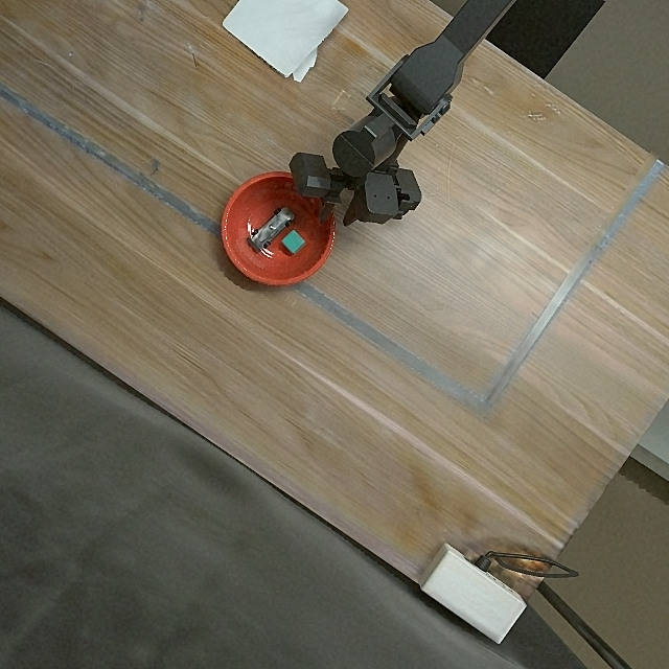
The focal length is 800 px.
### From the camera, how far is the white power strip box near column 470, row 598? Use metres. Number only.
1.15

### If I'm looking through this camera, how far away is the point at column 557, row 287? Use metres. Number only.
1.21

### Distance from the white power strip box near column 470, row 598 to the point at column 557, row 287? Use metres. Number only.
0.47

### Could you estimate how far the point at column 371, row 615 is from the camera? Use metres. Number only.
0.82

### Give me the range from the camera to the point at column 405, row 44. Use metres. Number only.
1.21

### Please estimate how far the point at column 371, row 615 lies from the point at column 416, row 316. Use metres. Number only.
0.50

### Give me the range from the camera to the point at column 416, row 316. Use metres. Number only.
1.21

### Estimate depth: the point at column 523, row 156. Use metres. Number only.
1.21

